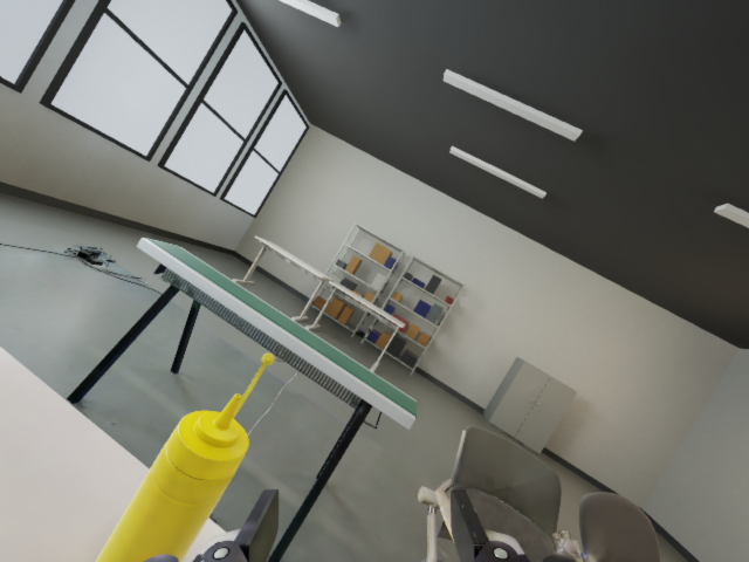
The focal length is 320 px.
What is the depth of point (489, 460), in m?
1.049
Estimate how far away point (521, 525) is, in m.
1.035
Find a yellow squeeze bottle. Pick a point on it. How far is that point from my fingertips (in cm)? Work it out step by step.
Where the fingertips would meet: at (365, 492), depth ~ 17.0 cm
Yellow squeeze bottle: at (146, 529), depth ~ 24.0 cm
Ahead = object depth - fingertip depth = 24.0 - 17.0 = 7.0 cm
Right of the fingertips ~ -16.8 cm
Down from the fingertips ~ 7.5 cm
Total distance = sqrt(ahead**2 + right**2 + down**2) = sqrt(7.0**2 + (-16.8)**2 + 7.5**2) = 19.7 cm
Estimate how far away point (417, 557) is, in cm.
159.2
